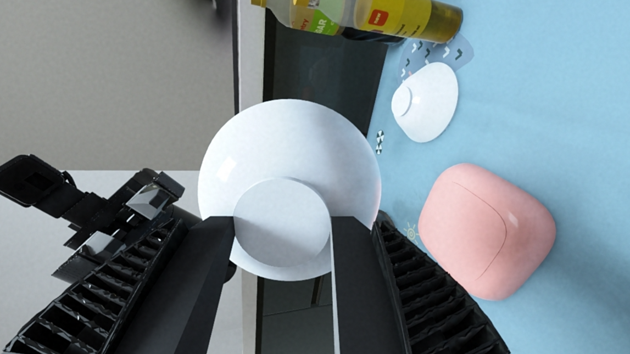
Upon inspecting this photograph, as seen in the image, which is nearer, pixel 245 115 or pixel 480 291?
pixel 245 115

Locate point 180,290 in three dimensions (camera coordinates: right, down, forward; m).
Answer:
(-0.039, 0.032, 0.068)

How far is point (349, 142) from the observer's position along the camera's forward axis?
105 millimetres

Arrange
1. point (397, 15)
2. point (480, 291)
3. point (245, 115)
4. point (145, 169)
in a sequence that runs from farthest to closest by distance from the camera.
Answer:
point (145, 169), point (397, 15), point (480, 291), point (245, 115)

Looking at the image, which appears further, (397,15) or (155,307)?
(397,15)

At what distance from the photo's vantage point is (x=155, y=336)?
58mm

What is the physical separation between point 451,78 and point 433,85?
0.072 ft

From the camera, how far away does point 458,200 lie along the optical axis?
10.19 inches

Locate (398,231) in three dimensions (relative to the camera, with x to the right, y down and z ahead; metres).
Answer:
(0.027, 0.018, 0.077)

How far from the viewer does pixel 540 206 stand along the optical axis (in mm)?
206

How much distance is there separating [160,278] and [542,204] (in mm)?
283

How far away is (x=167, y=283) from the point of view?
0.229 feet

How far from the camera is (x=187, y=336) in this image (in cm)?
6.1

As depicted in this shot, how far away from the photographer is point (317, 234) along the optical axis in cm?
9.6

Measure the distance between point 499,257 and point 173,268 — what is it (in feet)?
0.869

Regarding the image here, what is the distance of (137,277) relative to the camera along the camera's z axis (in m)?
0.068

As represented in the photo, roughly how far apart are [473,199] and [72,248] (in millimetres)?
420
